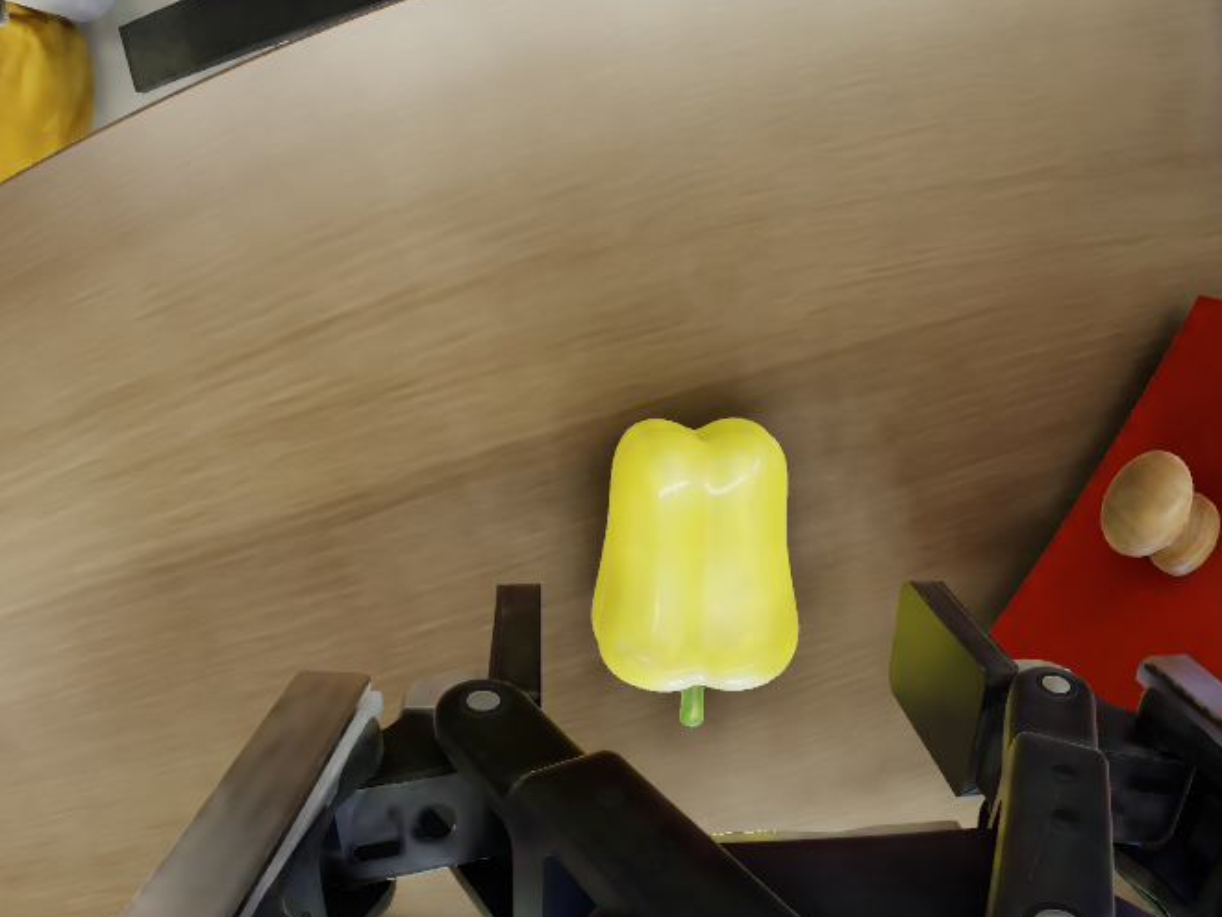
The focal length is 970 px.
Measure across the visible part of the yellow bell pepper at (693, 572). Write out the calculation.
True span ≈ 4.3 cm
Edges: (598, 572), (790, 572)
Apparent span = 790 - 598 = 192 px
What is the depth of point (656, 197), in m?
0.205
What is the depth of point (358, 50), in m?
0.194
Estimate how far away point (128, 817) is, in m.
0.270
